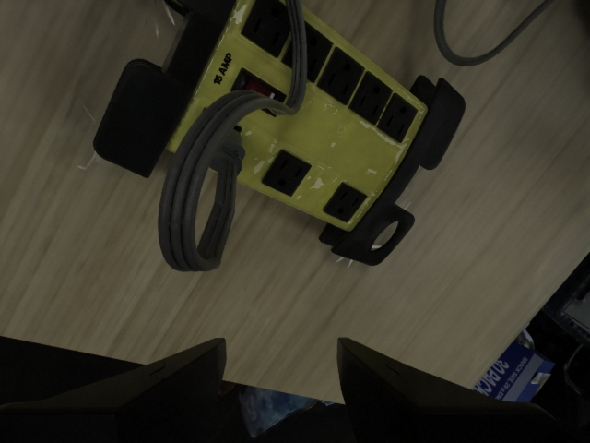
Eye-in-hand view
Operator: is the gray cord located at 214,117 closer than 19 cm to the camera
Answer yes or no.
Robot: Yes
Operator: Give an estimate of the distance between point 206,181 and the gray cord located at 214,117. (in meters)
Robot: 0.176 m
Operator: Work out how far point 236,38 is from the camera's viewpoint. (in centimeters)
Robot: 20.9 cm
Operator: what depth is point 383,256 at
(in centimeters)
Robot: 33.4 cm
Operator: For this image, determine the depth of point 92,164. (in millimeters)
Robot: 248 mm
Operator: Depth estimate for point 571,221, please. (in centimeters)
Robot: 47.5 cm
